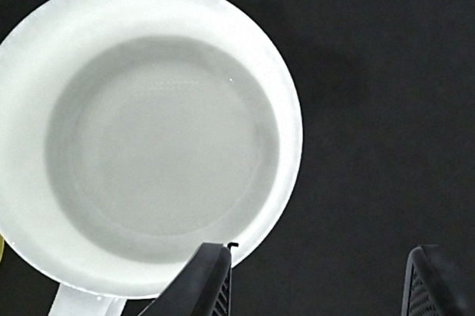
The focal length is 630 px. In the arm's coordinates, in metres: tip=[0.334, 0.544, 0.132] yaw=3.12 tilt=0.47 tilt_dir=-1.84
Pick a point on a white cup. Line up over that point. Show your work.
White cup: pixel (112, 154)
Spot straight below the gripper: (266, 230)
Offset right in the picture ~ -0.060 m
Offset up in the picture ~ 0.027 m
Picture right, in the arm's axes = (cos(yaw), sin(yaw)) = (cos(3.12), sin(3.12)) = (-1.000, 0.022)
Picture up, in the arm's axes = (-sin(yaw), cos(yaw)) = (-0.022, -1.000)
Move = offset right * picture right + offset up * picture up = -0.060 * (-1.000, 0.022) + 0.027 * (-0.022, -1.000) = (0.059, -0.028) m
Goal = tip + move = (0.334, 0.544) + (0.059, -0.028) = (0.393, 0.516) m
Length of the move = sqrt(0.059**2 + (-0.028)**2) = 0.065 m
Lined up to begin with (within 0.02 m)? 0.065 >= 0.02, so no
